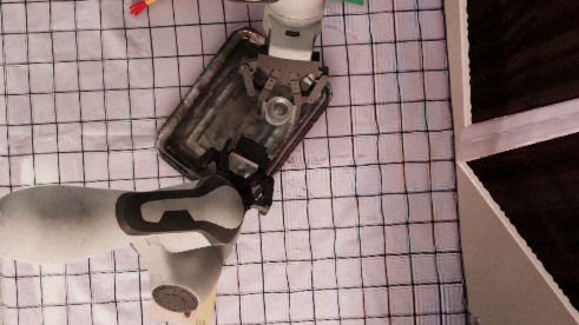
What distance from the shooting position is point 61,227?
3920 mm

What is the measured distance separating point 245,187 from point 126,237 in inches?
15.53

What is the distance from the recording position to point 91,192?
399.8 centimetres

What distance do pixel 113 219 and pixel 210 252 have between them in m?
0.27

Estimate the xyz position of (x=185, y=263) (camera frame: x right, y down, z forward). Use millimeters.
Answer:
(-150, 146, 4195)

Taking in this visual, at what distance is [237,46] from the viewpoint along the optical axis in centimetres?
452.8

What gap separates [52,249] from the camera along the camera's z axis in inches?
154.41

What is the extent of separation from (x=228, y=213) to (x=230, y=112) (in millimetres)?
425

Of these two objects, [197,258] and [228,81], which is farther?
[228,81]

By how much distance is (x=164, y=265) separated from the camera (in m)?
4.18

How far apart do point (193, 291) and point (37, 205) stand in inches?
14.48

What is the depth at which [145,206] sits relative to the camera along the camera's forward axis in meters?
4.02

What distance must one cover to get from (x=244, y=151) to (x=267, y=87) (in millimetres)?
102

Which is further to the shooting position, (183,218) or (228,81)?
(228,81)

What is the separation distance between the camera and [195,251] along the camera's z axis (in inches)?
165.86

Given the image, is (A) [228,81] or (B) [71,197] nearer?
(B) [71,197]

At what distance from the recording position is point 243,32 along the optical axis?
451.2 centimetres

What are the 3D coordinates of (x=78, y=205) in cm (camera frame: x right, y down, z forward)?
(-28.9, 5.9, 395.9)

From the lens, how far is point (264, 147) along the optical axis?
14.399ft

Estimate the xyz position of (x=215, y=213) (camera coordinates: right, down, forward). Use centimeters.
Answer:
(-10.6, 7.3, 411.3)
